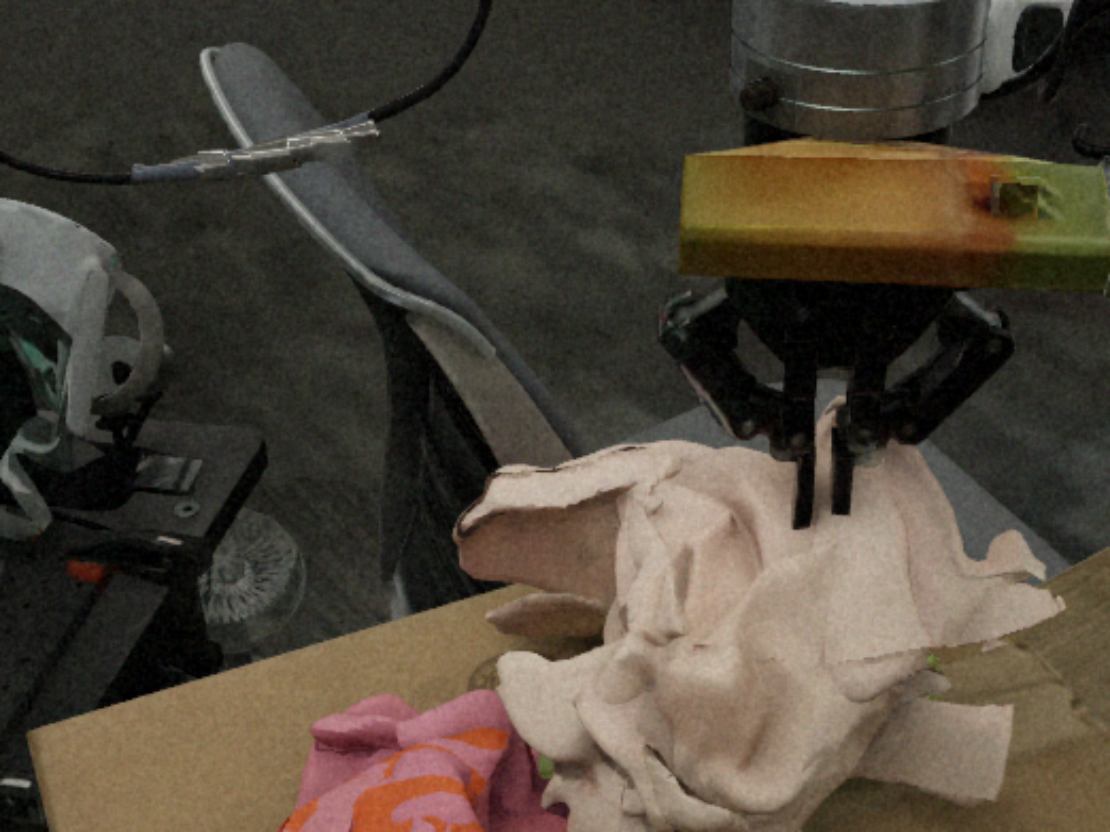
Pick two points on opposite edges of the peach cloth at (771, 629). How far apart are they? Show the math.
Physical size: about 15.7 cm
Opposite edges: (733, 447), (810, 814)
Apparent size = sqrt((810 - 733)^2 + (814 - 447)^2) = 375 px
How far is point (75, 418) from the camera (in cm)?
125.9
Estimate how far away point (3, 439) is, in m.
1.397
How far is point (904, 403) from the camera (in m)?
0.725
